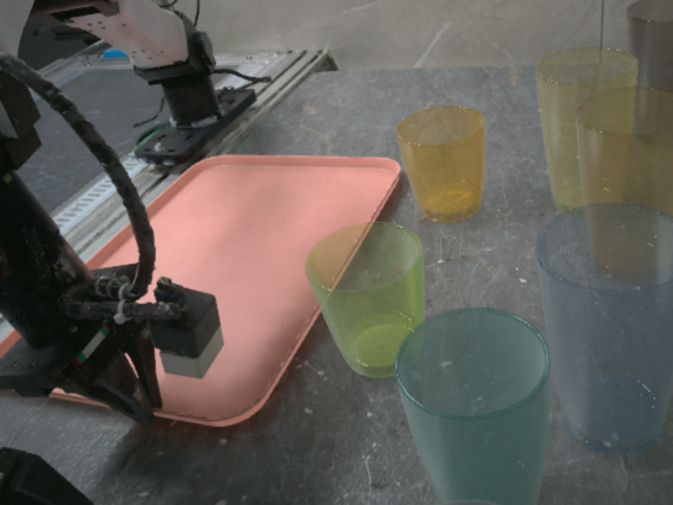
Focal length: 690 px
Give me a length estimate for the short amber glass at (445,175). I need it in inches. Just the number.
4.6
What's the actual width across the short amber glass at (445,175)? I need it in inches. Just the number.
3.0
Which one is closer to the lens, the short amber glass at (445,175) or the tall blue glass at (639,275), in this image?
tall blue glass
